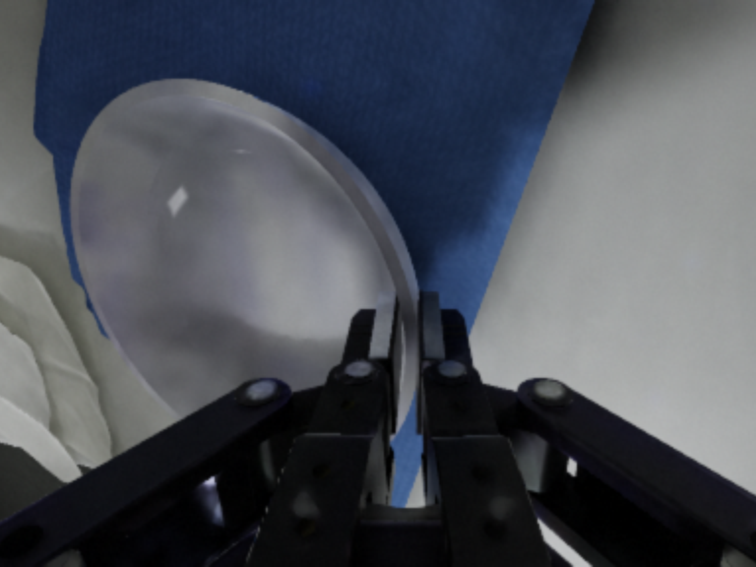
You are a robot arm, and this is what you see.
In which direction and by how much should the end effector translate sideways to align with the paper towel located at (8,371)? Tell me briefly.
Probably 0.279 m left.
How far is the paper towel located at (8,371) beyond where the jaws currently end, along the gripper axis? Tell me briefly.
0.151 m.
In the image seen by the wrist camera, must the arm shift upward or downward to aim at the paper towel located at (8,371)? Tell me briefly.
I'd say down.
